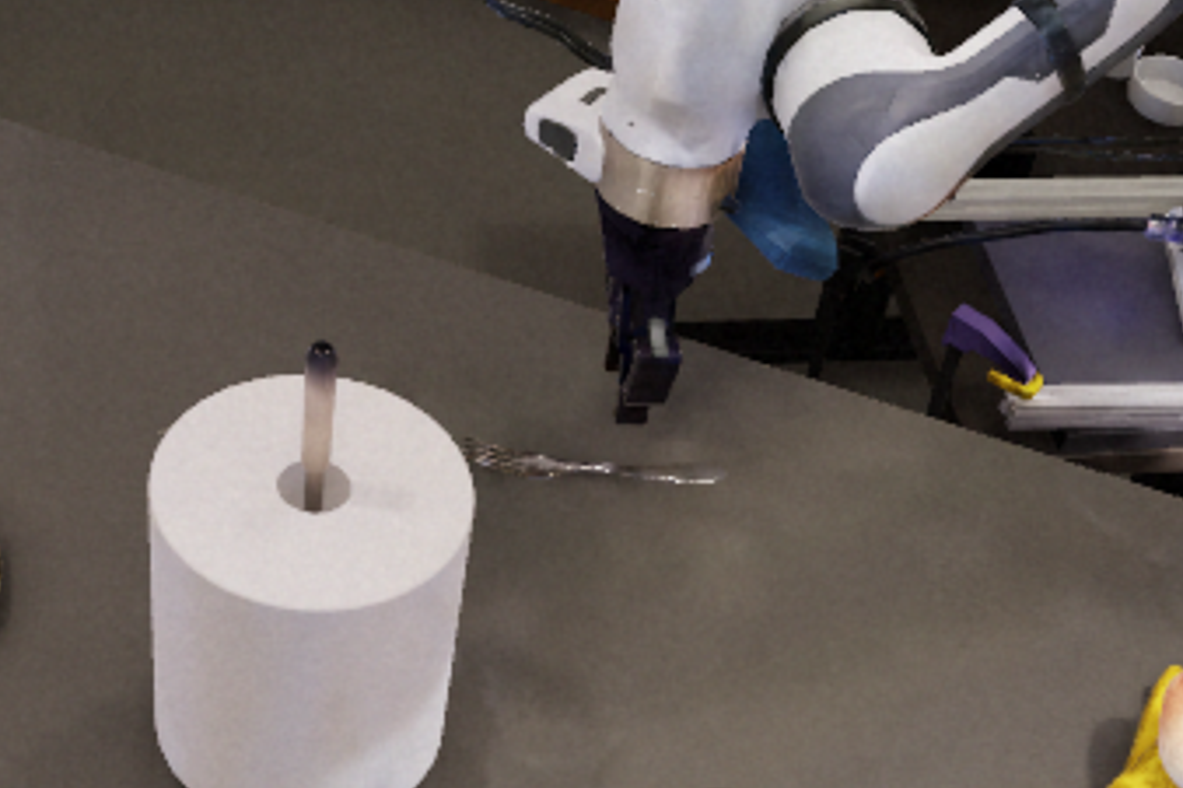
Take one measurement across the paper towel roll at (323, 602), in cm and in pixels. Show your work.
Physical span ≈ 16.2 cm
Edges: (151, 602), (458, 602)
Apparent span = 458 − 151 = 307 px
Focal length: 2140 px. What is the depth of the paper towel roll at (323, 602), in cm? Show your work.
Depth = focal length × physical span / apparent span = 2140 × 16.2 / 307 = 112.9 cm
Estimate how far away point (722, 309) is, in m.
2.986
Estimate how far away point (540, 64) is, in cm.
324.7
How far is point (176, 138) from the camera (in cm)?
297.5
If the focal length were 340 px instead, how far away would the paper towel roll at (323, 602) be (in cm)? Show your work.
Depth = focal length × physical span / apparent span = 340 × 16.2 / 307 = 17.9 cm
